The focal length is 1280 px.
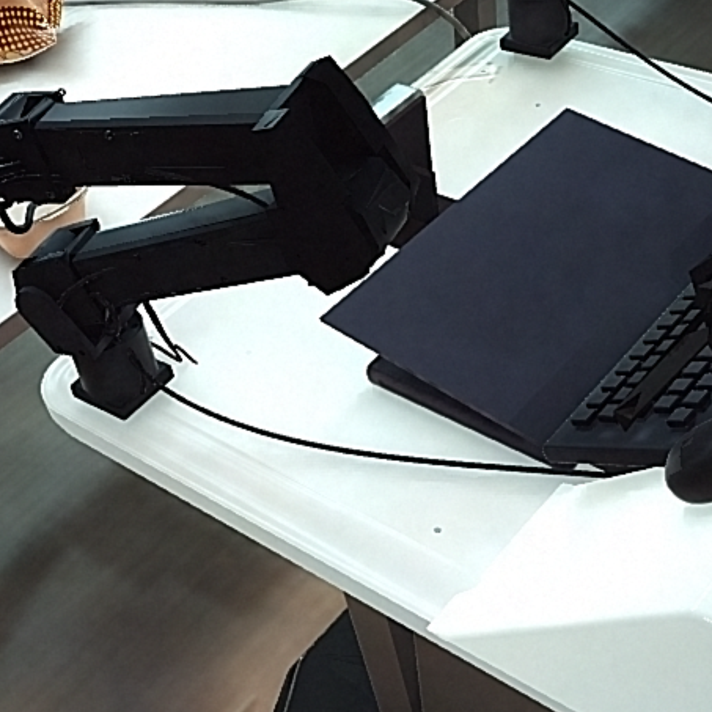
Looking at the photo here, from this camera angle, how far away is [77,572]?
1.859 meters

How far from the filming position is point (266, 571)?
1.825 m

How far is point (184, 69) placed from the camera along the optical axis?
1405 millimetres

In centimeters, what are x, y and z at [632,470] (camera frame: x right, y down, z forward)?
(18.9, 7.8, 87.7)

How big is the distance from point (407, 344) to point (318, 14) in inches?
25.07

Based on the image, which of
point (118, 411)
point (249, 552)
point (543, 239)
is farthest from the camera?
point (249, 552)

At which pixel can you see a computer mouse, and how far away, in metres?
(706, 451), 0.708 metres

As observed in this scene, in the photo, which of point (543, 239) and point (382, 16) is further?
point (382, 16)

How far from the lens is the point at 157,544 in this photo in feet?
6.183

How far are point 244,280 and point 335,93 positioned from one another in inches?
5.70

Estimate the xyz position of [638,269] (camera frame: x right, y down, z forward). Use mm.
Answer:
(223, -68, 1023)

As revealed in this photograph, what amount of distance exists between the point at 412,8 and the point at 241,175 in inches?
29.11

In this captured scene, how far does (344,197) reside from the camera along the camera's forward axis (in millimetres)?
751

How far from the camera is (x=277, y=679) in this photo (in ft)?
5.520

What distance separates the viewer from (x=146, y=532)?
190.6 cm

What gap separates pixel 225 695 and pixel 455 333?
88.0 centimetres

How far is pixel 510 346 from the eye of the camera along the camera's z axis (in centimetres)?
96.0

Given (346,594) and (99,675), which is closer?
(346,594)
